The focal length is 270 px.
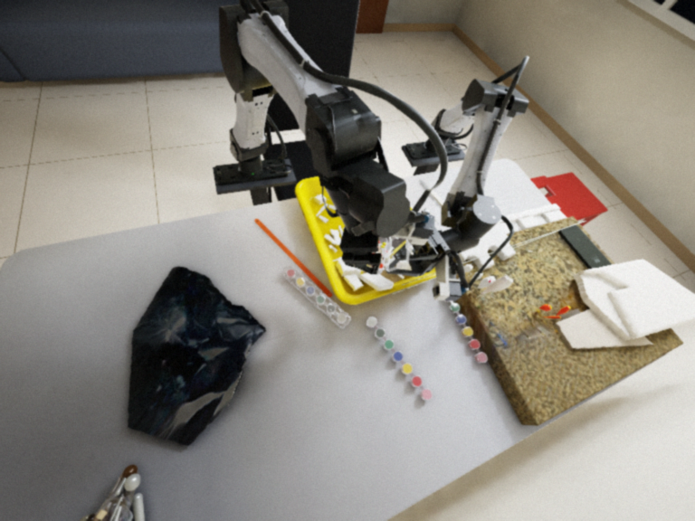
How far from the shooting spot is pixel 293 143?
1.41 metres

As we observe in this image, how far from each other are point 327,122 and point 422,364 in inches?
21.44

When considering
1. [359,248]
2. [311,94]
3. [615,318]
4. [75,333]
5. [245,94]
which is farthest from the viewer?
[615,318]

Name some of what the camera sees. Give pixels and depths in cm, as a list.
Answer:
- black plastic bag (167,370): 52.4 cm
- white foam block (635,302): 68.3 cm
- black phone (575,236): 81.4 cm
- thin foam sheet (587,321): 67.9 cm
- wrapped paint pot strip (307,288): 65.3 cm

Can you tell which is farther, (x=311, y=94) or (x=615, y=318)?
(x=615, y=318)

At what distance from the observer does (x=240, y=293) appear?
0.65 meters

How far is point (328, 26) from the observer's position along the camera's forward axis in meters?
1.05

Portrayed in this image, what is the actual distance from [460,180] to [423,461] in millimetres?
585

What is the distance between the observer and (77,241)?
2.142 ft

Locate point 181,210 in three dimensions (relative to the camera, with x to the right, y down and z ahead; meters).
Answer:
(-1.001, -0.303, 1.657)

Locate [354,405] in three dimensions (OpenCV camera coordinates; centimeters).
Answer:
(1.4, 30.2, 57.1)

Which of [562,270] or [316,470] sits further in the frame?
[562,270]

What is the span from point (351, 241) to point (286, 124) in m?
1.14

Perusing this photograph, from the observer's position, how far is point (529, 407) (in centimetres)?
57.1

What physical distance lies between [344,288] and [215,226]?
14.83 inches

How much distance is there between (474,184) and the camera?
0.59 m

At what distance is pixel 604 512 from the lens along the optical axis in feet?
1.43

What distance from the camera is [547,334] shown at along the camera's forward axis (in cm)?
65.7
